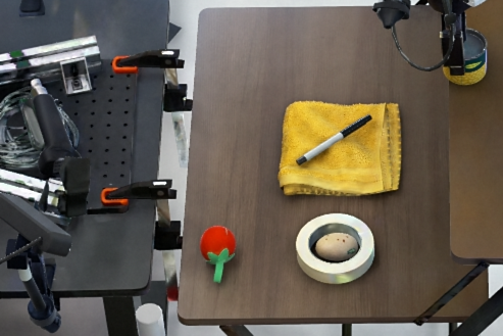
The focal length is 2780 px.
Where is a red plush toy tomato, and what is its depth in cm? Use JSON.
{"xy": [214, 241], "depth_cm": 403.4}
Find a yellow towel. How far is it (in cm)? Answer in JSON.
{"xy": [371, 172], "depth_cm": 415.8}
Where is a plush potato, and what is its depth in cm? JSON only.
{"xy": [337, 241], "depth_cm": 404.5}
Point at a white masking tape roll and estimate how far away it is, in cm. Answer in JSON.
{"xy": [341, 270], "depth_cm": 402.1}
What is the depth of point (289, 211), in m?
4.133
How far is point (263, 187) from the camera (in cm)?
416.8
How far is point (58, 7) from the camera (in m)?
4.349
